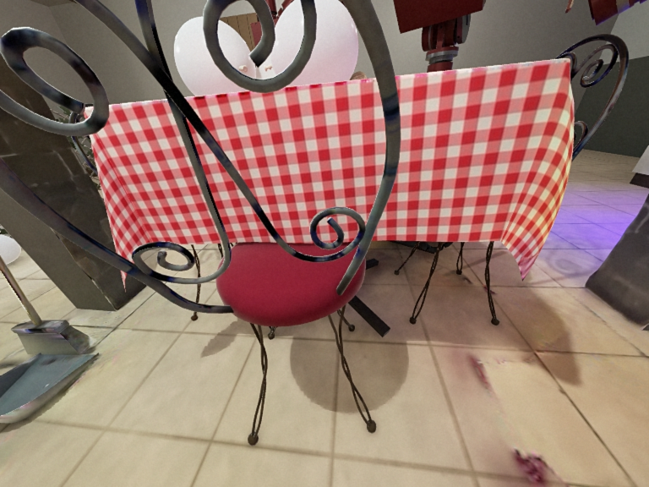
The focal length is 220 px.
[request] What is the distance between the camera and the broom near x=40, y=333? (Unit: inches)
[reply] 28.9 inches
[request] Tell me how far into the scene the long-handled dustpan near x=18, y=397 sits, measured from the camera. (Unit: inches)
[reply] 25.8 inches
[request] From the camera, how far is the spot at x=179, y=279? (Unit: inches)
[reply] 10.3 inches
[request] Which of the spot at x=52, y=369 and the iron chair near x=324, y=279 is at the greater distance from the camera?
[reply] The spot at x=52, y=369
[request] Determine whether the spot at x=202, y=90 is positioned farther from the camera than the spot at x=340, y=23. Return a boolean.
[reply] True
